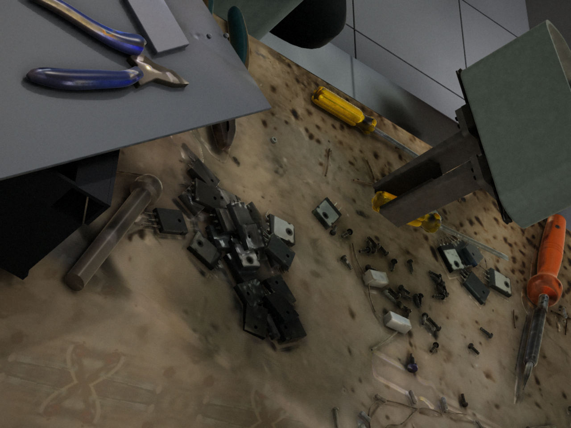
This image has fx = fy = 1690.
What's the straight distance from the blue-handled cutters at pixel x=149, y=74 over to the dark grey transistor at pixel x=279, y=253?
0.26 m
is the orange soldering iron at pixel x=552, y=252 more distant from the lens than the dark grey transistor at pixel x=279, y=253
Yep
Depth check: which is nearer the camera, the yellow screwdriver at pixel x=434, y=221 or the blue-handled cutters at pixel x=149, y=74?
The blue-handled cutters is nearer the lens.
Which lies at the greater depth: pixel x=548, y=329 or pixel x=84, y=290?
The farther one is pixel x=548, y=329.
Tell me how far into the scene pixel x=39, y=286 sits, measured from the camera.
Roughly 1.16 m from the viewpoint.
